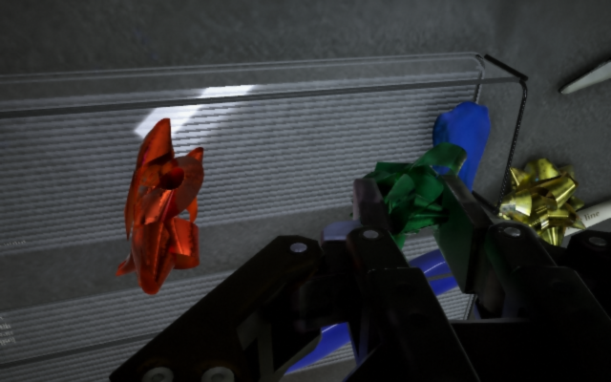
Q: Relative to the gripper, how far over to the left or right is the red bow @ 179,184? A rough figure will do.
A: Probably 8 cm left.
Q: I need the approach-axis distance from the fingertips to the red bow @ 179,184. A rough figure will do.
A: Around 1 cm to go.
